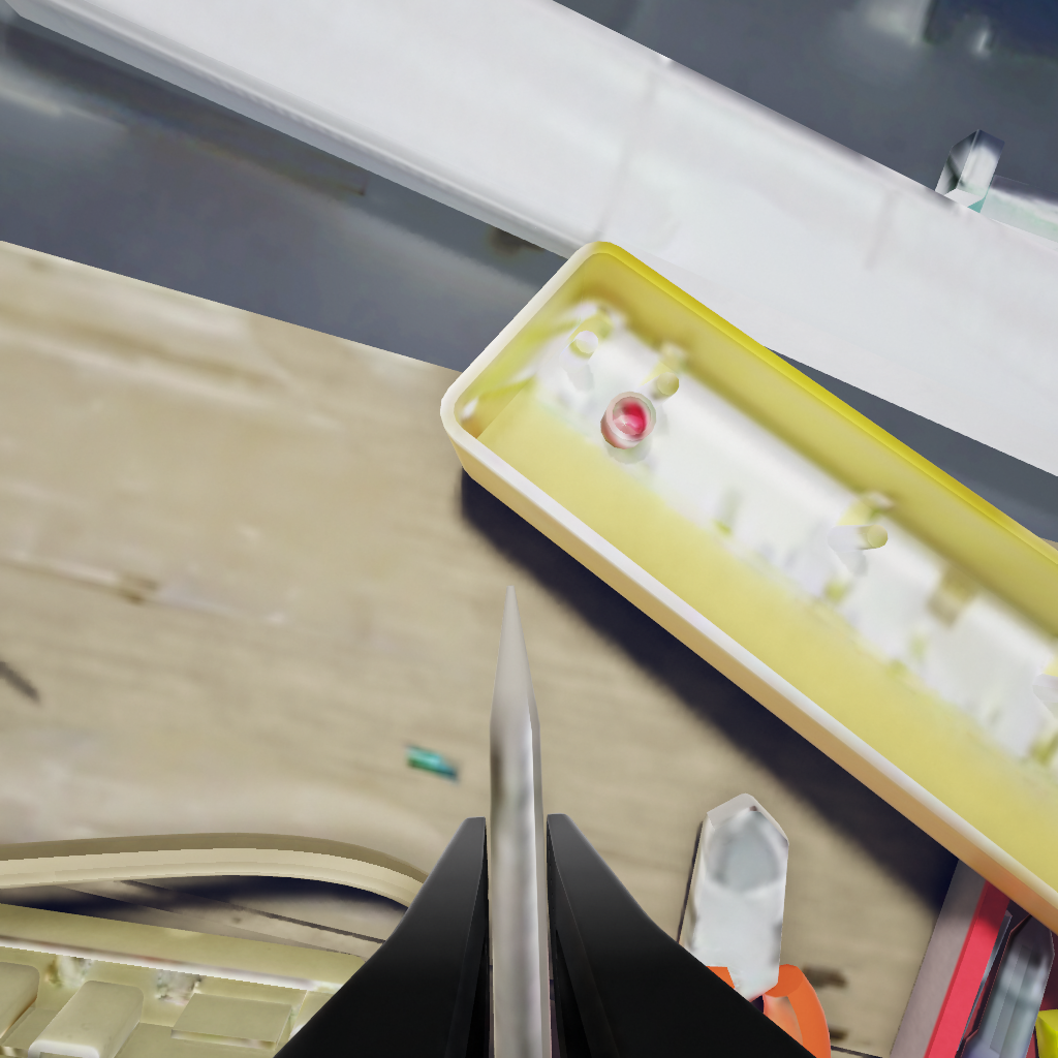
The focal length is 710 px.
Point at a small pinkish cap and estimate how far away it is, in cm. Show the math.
Position in the image: (629, 417)
Edges: (606, 441), (648, 398)
Apparent size = sqrt((648 - 606)^2 + (441 - 398)^2) = 60 px
Physical size ≈ 1.4 cm
Distance from the camera = focal length * physical size / apparent size = 710 * 1.4 / 60 = 16.6 cm
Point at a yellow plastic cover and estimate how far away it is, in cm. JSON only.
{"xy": [865, 560], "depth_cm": 16.8}
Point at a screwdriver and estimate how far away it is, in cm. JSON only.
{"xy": [527, 947], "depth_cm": 9.8}
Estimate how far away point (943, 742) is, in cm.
16.3
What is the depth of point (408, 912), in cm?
7.3
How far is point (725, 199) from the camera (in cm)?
19.6
